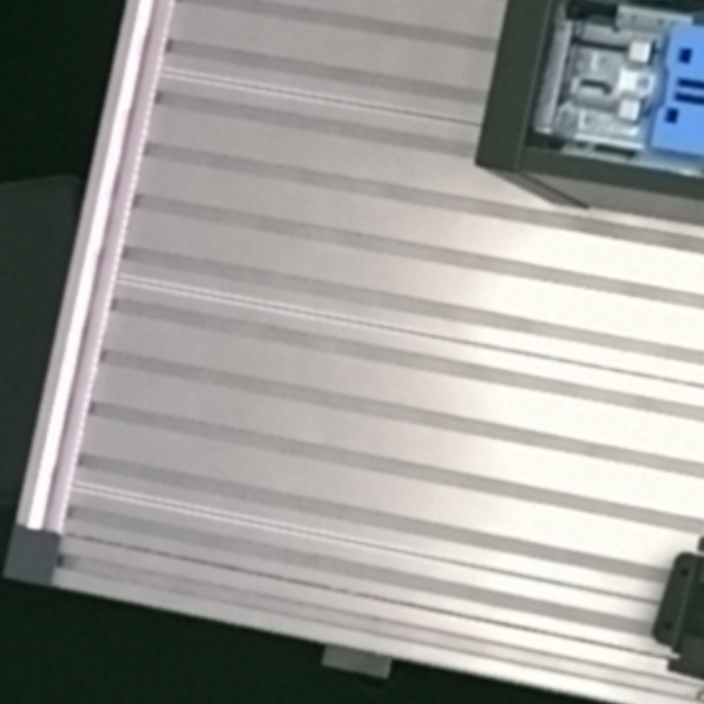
[INFO] the spot at column 563, row 520 distance from lens: 3.68 metres.
[INFO] distance camera to the spot at column 395, row 125: 3.77 metres.
[INFO] more distant of the spot at column 177, row 671 / the spot at column 212, row 510: The spot at column 177, row 671.
[INFO] the spot at column 356, row 302 depth estimate: 3.76 metres.
[INFO] the spot at column 321, row 487 depth from viewpoint: 3.75 metres.
[INFO] the spot at column 551, row 590 depth estimate: 3.68 metres.
